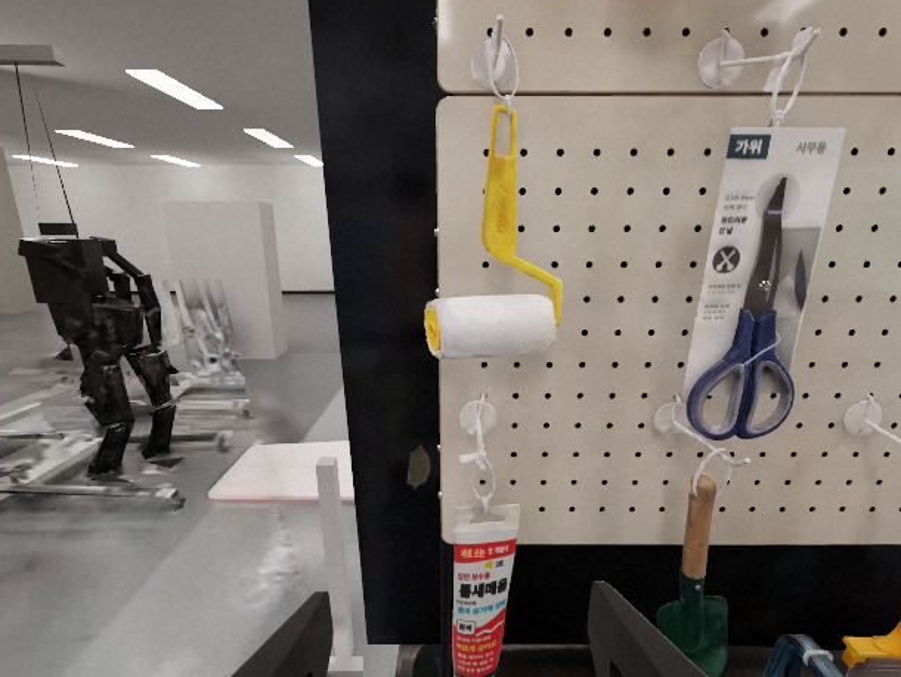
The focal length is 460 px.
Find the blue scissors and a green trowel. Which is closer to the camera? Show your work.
Blue scissors: at (792, 194), depth ~ 29.1 cm
Green trowel: at (706, 636), depth ~ 40.3 cm
Depths: 29.1 < 40.3
Answer: blue scissors
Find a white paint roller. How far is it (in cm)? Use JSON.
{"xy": [533, 314], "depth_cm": 29.8}
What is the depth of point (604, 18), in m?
0.342
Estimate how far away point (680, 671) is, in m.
0.071
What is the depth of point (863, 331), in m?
0.403
